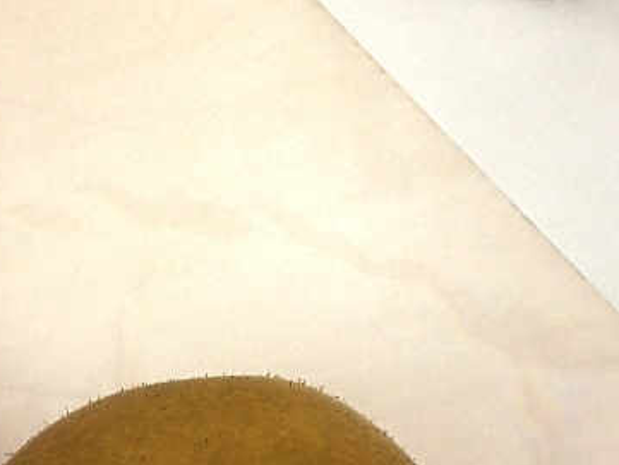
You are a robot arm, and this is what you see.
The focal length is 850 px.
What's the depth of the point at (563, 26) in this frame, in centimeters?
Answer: 17.9 cm.
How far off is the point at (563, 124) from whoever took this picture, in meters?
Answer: 0.171 m.
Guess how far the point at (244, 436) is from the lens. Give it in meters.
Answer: 0.078 m.
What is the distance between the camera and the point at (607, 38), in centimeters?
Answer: 17.8 cm.
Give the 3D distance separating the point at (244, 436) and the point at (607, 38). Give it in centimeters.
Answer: 13.5 cm.
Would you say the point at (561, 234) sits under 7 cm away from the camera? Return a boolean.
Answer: False
